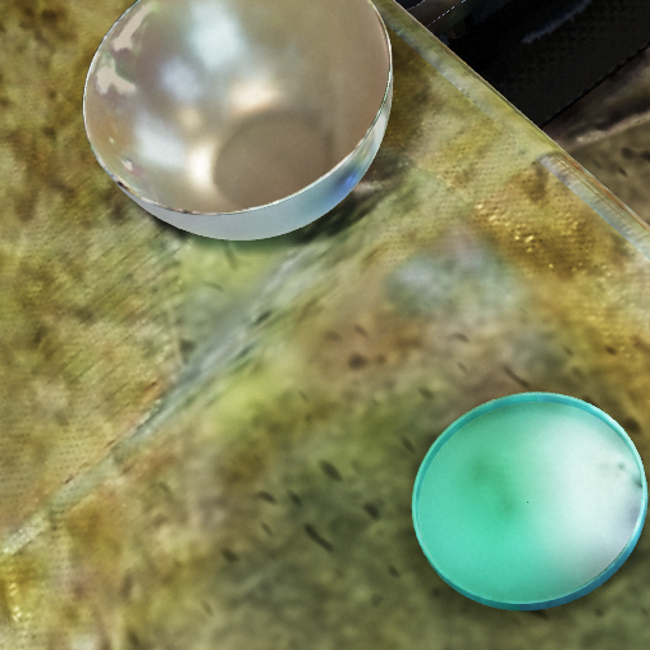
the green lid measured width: 0.087 m
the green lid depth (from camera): 0.913 m
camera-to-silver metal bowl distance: 1.012 m
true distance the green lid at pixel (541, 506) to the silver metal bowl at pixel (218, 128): 0.222 m
